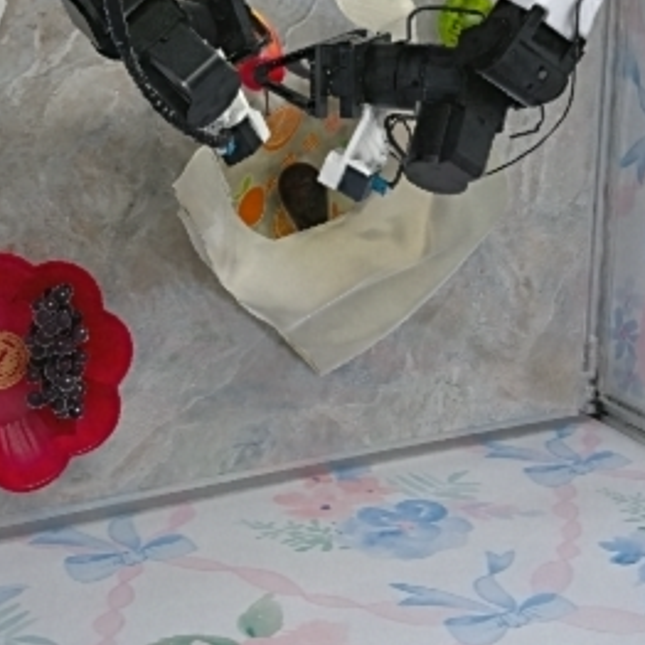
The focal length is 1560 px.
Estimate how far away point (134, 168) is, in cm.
161.4
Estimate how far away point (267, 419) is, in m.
1.786
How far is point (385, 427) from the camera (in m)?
1.869
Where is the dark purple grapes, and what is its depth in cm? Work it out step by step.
Position in the image: (55, 350)
Endpoints: (55, 288), (55, 413)
Apparent span = 413 − 288 = 125 px
Actual span ≈ 13.0 cm
Distance = focal length × actual span ÷ apparent span = 1560 × 13.0 ÷ 125 = 162.2 cm
